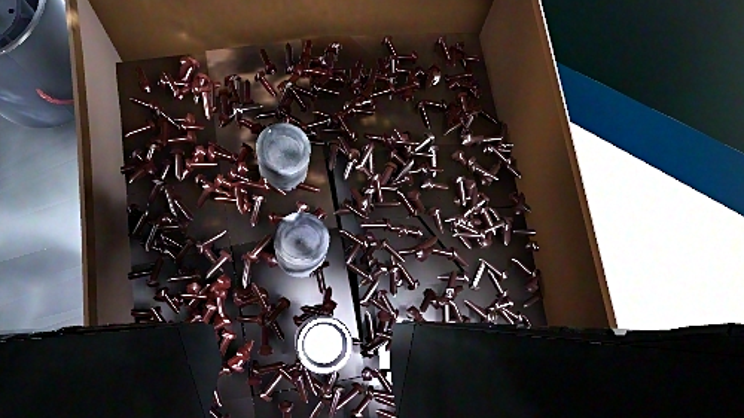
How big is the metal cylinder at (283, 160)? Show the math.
Real size ≈ 2.3 cm
Opposite edges: (283, 123), (283, 190)
Size in the image = 190 − 123 = 67 px
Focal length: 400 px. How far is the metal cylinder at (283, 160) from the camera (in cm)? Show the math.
Distance = focal length × real size / size in the image = 400 × 2.3 / 67 = 13.7 cm
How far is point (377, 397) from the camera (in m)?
0.143
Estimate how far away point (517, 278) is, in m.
0.161
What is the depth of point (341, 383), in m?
0.143
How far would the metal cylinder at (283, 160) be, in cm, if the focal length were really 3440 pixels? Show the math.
Distance = focal length × real size / size in the image = 3440 × 2.3 / 67 = 118.1 cm
